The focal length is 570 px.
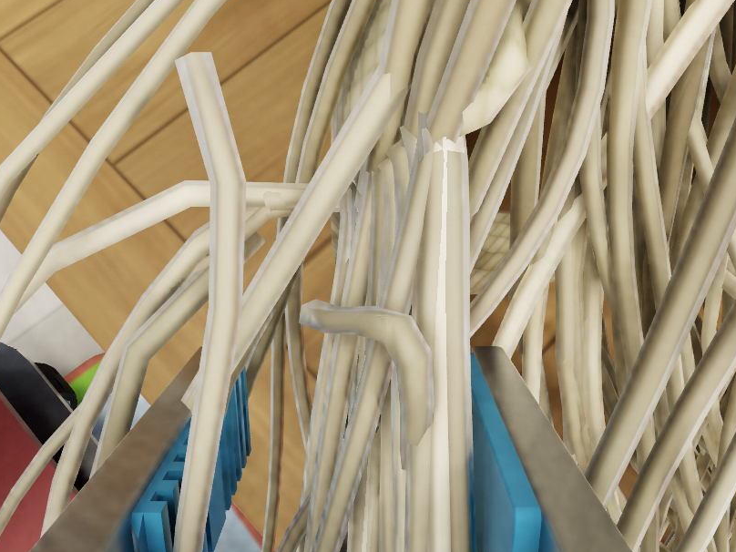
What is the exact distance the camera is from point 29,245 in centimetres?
8.3

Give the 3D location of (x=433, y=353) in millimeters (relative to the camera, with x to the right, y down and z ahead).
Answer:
(8, 10, 72)

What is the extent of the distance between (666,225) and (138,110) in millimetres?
87

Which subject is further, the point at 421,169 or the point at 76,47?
the point at 76,47

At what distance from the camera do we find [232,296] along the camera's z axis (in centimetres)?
5.8

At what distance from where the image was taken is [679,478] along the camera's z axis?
0.114 meters

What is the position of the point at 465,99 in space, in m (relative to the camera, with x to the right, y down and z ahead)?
(0.010, -0.019, 0.061)

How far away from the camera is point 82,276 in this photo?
288 mm

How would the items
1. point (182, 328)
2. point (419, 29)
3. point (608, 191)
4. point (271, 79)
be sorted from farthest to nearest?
point (271, 79) → point (182, 328) → point (608, 191) → point (419, 29)

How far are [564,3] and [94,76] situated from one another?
5.9 centimetres

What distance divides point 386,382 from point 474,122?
0.035 meters

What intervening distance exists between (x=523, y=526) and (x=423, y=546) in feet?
0.069

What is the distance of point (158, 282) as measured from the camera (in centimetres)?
10.4

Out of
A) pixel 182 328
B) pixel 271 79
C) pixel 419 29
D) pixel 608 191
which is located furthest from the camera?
pixel 271 79

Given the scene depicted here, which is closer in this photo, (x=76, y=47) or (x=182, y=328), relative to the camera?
(x=182, y=328)

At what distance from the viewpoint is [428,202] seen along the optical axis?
67mm

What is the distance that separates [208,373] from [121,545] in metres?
0.022

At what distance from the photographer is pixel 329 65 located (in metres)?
0.096

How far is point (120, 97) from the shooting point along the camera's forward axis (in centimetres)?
32.4

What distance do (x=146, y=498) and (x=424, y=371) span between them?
36 mm

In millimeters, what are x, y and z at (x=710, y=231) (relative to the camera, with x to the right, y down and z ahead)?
(45, -6, 74)

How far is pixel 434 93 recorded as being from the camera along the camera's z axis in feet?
0.211
